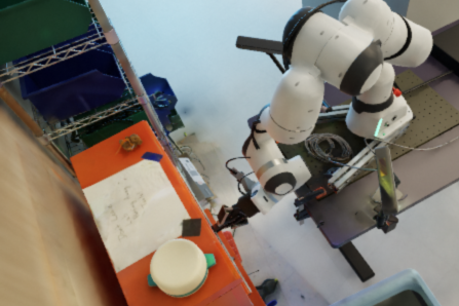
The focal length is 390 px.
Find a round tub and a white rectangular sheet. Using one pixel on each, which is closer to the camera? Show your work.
Round tub: at (171, 270), depth ≈ 85.2 cm
White rectangular sheet: at (128, 213), depth ≈ 101.6 cm
Depths: 85.2 < 101.6
Answer: round tub
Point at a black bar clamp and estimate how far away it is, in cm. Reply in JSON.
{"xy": [301, 199], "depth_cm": 120.2}
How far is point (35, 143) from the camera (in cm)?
116.7
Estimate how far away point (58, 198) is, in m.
1.080
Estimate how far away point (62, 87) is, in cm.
112.4
